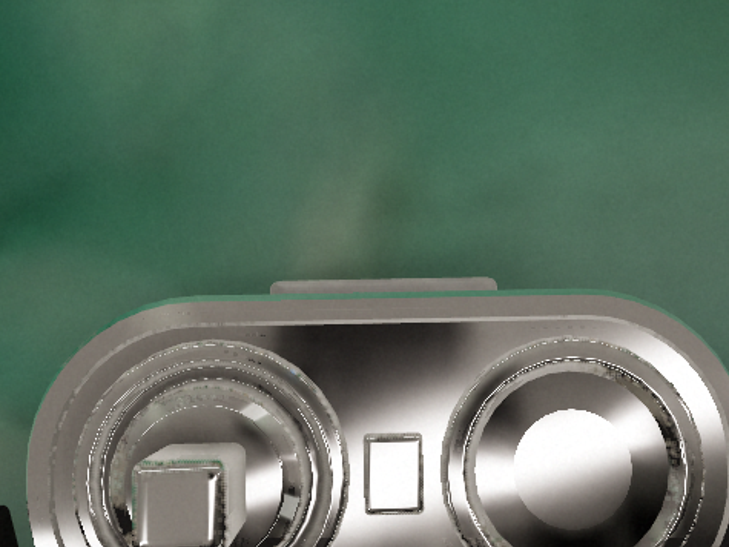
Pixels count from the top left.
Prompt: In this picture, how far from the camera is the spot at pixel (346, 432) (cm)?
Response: Approx. 8.8 cm

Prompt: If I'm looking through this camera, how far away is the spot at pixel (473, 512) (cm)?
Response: Approx. 8.6 cm

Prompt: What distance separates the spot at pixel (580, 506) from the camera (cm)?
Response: Approx. 8.7 cm

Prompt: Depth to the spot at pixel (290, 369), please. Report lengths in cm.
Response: Approx. 8.7 cm

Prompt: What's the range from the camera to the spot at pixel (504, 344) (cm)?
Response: Approx. 8.8 cm

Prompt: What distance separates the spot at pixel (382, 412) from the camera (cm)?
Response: Approx. 8.8 cm

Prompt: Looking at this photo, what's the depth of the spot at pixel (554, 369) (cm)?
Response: Approx. 8.8 cm

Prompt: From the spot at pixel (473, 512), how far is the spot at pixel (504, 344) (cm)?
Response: Approx. 1.7 cm

